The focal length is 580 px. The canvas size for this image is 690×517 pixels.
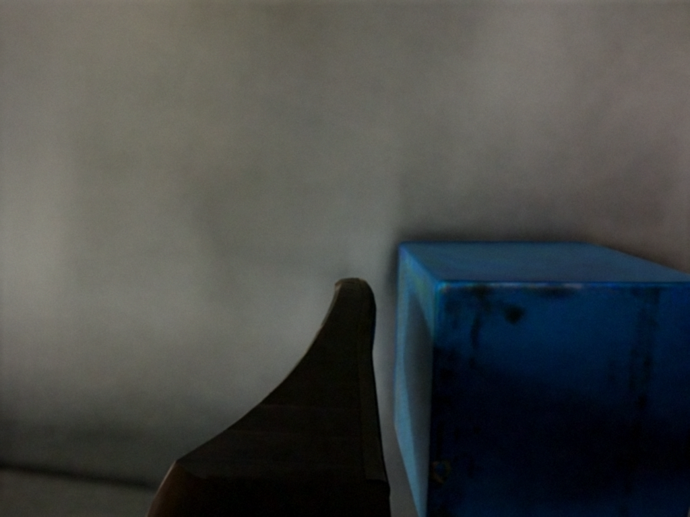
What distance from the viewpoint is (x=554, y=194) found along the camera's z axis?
0.148 metres

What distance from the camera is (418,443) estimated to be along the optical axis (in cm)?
11.6

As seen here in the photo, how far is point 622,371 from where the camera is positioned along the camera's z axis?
0.335 ft

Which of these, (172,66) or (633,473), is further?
(172,66)

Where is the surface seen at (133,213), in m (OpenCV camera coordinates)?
(-0.052, -0.011, 0.144)

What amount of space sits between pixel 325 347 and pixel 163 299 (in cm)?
7.1

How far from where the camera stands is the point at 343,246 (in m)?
0.148

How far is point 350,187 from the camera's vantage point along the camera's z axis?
0.477ft

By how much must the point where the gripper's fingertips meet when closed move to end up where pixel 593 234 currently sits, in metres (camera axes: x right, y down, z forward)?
(0.025, -0.019, 0.023)

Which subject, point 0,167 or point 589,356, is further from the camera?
point 0,167

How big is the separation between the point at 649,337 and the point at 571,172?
0.190 ft

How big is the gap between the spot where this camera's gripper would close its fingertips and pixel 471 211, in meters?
0.033

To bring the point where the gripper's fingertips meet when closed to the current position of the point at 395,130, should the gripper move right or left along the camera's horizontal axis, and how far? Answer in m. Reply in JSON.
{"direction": "left", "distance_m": 0.026}

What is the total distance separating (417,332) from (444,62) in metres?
0.067

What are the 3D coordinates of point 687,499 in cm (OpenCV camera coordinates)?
(6.3, 4.4, 10.7)

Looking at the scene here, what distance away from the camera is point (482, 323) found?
0.327 feet

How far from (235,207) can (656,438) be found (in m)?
0.103

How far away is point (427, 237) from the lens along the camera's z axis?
0.486 feet

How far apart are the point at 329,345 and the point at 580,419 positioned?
48mm

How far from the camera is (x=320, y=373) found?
8.4cm

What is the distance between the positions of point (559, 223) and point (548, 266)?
0.131 feet

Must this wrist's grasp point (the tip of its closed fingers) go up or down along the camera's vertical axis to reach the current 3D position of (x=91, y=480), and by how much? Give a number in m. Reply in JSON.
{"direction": "down", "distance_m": 0.047}

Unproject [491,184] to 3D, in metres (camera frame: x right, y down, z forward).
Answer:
(0.037, -0.019, 0.147)

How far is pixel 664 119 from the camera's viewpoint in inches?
5.73
